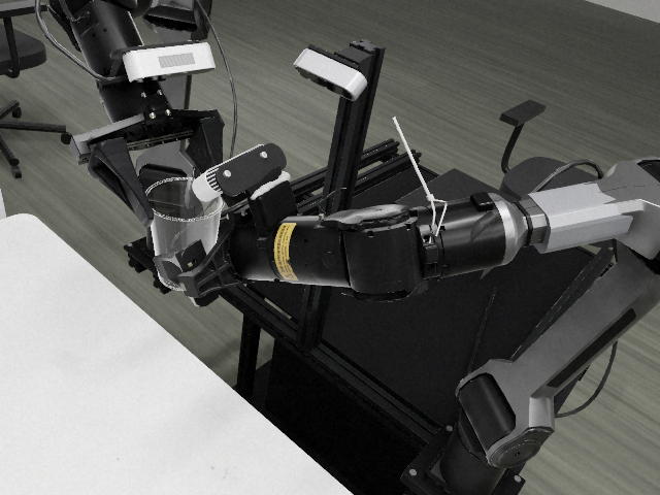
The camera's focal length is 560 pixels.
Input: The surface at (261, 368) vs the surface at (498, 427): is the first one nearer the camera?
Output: No
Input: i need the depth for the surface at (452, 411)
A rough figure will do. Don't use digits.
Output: Eighty-five centimetres
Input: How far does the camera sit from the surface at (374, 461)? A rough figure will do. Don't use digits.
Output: One hundred eighteen centimetres
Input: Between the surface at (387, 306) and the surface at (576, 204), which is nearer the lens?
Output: The surface at (576, 204)
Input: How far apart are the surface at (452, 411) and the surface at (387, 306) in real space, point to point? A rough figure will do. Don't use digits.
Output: Twenty-three centimetres
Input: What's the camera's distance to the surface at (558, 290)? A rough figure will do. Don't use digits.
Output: One hundred fifteen centimetres
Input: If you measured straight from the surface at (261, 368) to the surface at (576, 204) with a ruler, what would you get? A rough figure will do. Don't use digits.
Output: One hundred seventeen centimetres
